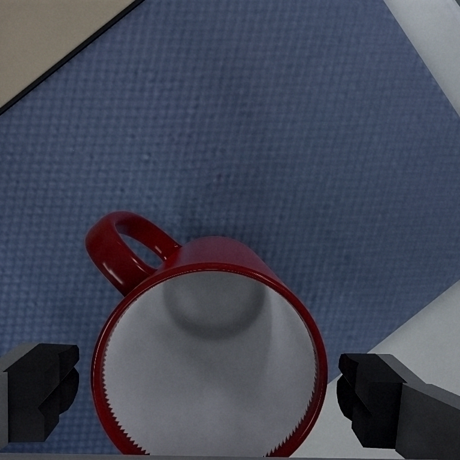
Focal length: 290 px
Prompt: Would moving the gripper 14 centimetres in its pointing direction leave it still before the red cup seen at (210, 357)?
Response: Nope.

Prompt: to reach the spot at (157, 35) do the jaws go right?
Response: Nope.

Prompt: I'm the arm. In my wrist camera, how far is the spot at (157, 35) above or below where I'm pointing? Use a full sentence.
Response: In the gripper frame, the vertical correction needed to align with the spot at (157, 35) is 14.6 centimetres up.

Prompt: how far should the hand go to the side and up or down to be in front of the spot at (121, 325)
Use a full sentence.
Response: Pointing the fingers straight at the spot at (121, 325) calls for a shift of 2.9 centimetres left and 1.1 centimetres up.

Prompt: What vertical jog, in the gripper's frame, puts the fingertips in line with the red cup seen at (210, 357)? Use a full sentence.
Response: In the gripper frame, the vertical correction needed to align with the red cup seen at (210, 357) is 3.0 centimetres down.

